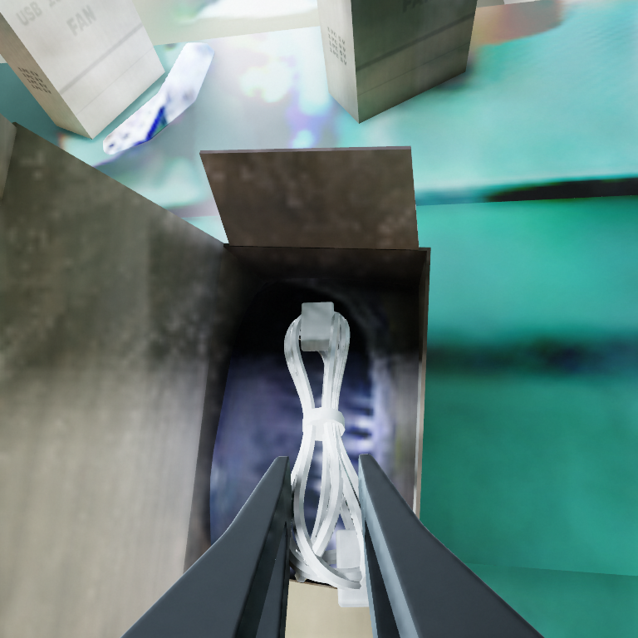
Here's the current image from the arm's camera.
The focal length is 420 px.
Query: Does pixel (x=198, y=504) or pixel (x=496, y=355) sit farther from the camera? Tell me briefly.
Result: pixel (x=496, y=355)
Query: Camera distance of pixel (x=493, y=379) in millimetres? Tell me briefly.
Result: The depth is 430 millimeters.
Query: Can you tell if pixel (x=382, y=61) is closer to the camera than pixel (x=449, y=405)?
Result: No
Query: How far off is pixel (x=56, y=141) from whoever took this picture in millimetres? Tell me briefly.
Result: It's about 727 millimeters away.
Query: Camera-to-pixel (x=571, y=262) range in millimetres? Tell me briefly.
Result: 480 millimeters, roughly.
Query: What distance separates pixel (x=382, y=61) from pixel (x=56, y=141) in millimetres? Tell me briefly.
Result: Looks like 560 millimeters.
